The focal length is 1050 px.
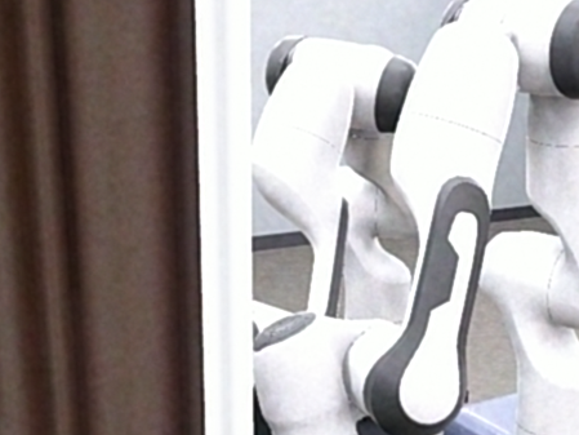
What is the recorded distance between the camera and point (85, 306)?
0.51 m

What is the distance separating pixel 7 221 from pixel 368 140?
1.10 meters

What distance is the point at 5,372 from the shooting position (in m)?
0.51

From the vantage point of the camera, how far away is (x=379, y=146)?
157.4cm

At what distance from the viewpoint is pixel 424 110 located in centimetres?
105.0

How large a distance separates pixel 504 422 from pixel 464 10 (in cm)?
75.3

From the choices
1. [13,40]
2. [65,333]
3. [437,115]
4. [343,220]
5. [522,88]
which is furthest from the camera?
[343,220]

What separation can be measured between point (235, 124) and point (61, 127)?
0.249 feet

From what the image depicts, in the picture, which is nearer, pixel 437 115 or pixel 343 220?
pixel 437 115

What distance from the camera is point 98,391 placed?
521mm

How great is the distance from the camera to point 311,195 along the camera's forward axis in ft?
4.27

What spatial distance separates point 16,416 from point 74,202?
10.9 centimetres

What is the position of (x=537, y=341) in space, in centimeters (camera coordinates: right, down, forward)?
(31.3, 15.5, 129.1)

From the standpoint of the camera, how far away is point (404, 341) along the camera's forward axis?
97.7 centimetres

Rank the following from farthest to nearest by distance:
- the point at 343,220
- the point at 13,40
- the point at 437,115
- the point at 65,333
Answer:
1. the point at 343,220
2. the point at 437,115
3. the point at 65,333
4. the point at 13,40

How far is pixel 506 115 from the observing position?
3.480 feet

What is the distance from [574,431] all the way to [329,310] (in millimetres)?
351

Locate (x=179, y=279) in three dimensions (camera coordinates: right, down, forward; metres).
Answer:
(-0.051, 0.030, 0.513)

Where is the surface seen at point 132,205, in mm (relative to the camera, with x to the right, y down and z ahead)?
(-71, -4, 502)

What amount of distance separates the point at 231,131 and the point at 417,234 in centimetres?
123.1

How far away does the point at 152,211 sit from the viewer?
1.653ft

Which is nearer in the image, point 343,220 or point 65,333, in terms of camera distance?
point 65,333
